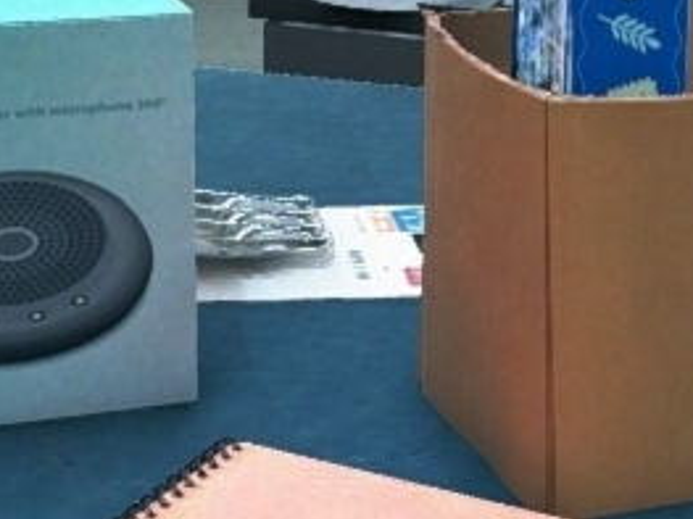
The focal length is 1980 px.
Give an estimate of the distance between pixel [407, 25] and pixel [362, 496]. Give it in centimeters. Tell me briefly.
The distance is about 71.2 cm.
Pixel [407, 25] and pixel [588, 306]: which is further from the camera? Tell me briefly.
Pixel [407, 25] is farther.
Depth estimate for pixel [133, 351], please. Give it in centimeters. Tell me briefly.
It's about 74.5 cm away.
